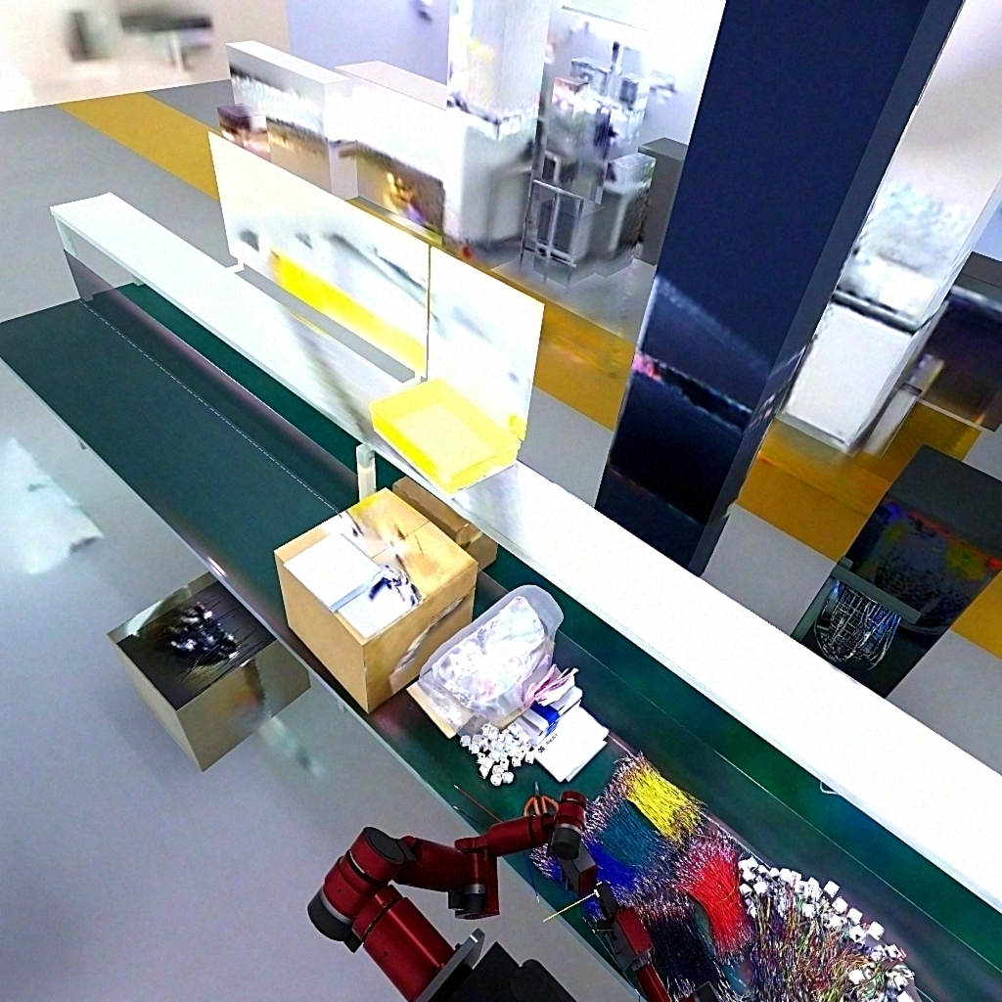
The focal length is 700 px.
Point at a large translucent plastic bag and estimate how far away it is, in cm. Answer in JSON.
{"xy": [475, 676], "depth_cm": 189.3}
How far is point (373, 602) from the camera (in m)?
1.868
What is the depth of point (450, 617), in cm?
208.3
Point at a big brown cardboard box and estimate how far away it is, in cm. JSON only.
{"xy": [394, 533], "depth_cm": 205.2}
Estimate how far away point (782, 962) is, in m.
1.634
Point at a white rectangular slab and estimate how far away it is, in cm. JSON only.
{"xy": [569, 735], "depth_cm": 202.2}
